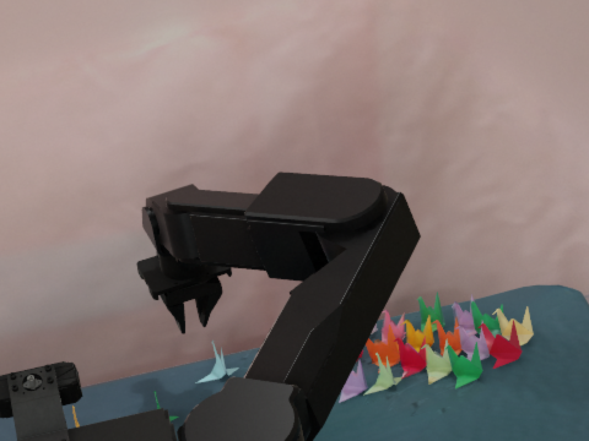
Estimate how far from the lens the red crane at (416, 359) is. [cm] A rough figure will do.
329 cm.

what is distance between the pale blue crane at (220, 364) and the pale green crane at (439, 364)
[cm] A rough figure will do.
29 cm.

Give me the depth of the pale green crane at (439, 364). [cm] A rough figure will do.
327 cm.

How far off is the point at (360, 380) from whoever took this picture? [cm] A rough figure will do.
326 cm.

